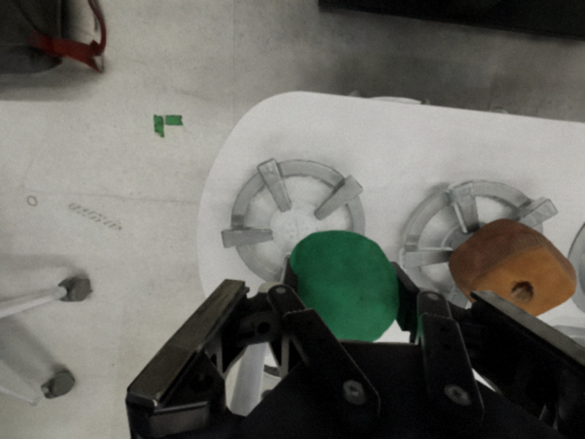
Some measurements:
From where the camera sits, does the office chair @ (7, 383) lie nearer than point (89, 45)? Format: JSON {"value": false}
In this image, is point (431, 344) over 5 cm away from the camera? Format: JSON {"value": true}
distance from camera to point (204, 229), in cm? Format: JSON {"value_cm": 28.3}
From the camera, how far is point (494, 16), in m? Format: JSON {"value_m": 0.576}
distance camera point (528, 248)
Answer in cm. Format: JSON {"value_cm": 19.7}
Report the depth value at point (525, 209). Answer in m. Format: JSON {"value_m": 0.247}
